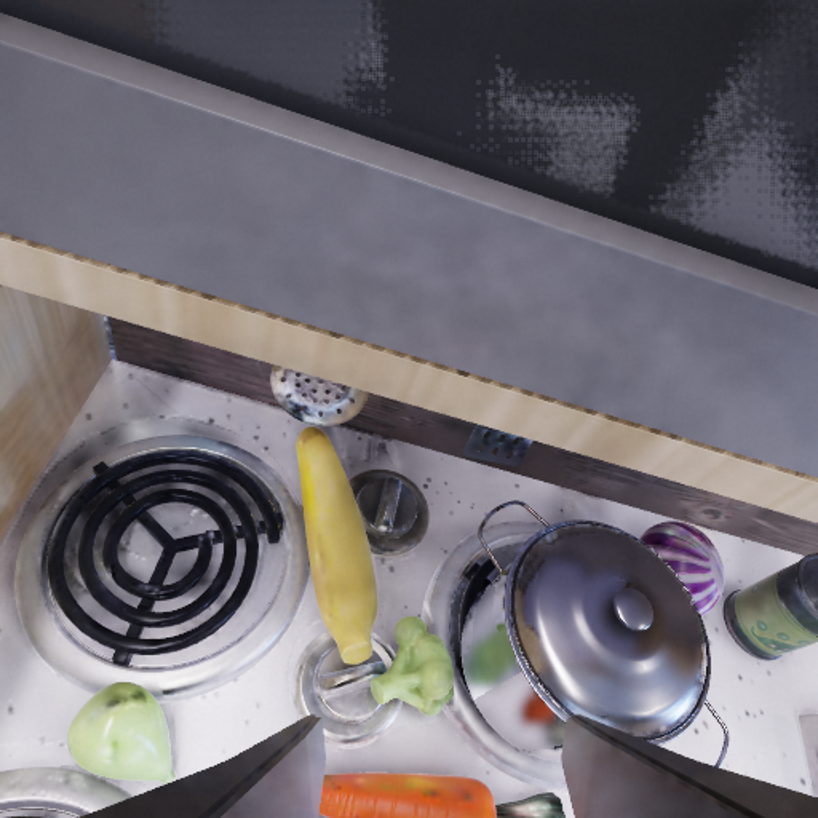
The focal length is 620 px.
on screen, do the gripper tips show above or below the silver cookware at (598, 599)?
below
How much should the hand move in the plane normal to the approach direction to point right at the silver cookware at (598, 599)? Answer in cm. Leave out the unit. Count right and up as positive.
(7.0, -7.2)
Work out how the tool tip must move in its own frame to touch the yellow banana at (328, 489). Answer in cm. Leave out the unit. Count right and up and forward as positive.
(-4.8, -6.9, 19.8)
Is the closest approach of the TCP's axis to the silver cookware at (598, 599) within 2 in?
no
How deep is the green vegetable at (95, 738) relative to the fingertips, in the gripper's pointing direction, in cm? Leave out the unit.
8.6
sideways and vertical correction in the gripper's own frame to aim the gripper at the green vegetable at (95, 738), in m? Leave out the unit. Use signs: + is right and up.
(-0.126, -0.111)
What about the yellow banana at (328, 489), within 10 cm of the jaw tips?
no
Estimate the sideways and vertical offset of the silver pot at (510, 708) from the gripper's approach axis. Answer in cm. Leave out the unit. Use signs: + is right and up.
(3.6, -12.1)
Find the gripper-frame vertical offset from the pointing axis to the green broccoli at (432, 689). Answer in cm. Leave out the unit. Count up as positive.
-12.7
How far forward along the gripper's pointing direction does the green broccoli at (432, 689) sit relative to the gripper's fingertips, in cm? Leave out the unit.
12.3
